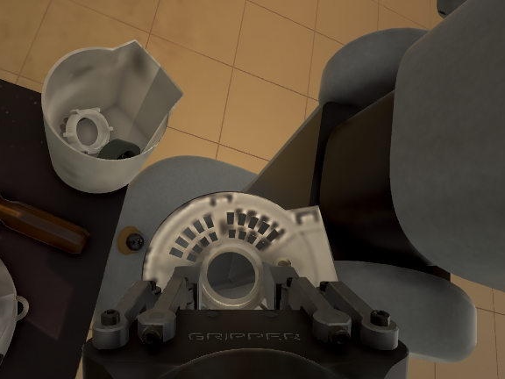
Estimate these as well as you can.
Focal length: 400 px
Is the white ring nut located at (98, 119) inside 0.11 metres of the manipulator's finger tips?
Nope

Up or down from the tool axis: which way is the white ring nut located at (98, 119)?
Up

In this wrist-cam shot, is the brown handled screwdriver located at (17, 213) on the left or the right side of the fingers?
Left

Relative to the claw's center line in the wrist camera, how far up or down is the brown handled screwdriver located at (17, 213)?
Up 0.005 metres

